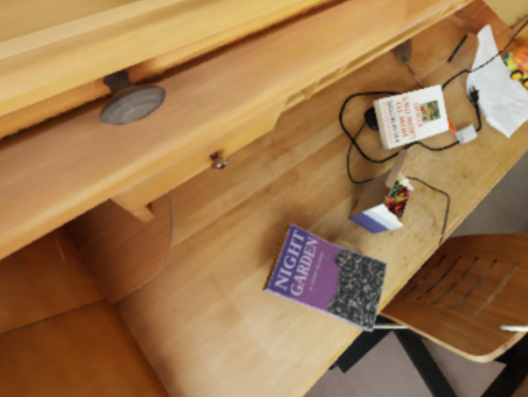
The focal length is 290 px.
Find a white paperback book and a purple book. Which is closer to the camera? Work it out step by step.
White paperback book: at (400, 117), depth ≈ 61.3 cm
Purple book: at (316, 288), depth ≈ 42.4 cm
Depths: 42.4 < 61.3
Answer: purple book
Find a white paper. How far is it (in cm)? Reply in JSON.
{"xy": [505, 93], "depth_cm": 76.9}
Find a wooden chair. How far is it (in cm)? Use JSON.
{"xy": [460, 299], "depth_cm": 62.1}
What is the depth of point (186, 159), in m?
0.29
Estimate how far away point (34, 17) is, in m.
0.09
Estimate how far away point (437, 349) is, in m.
1.24
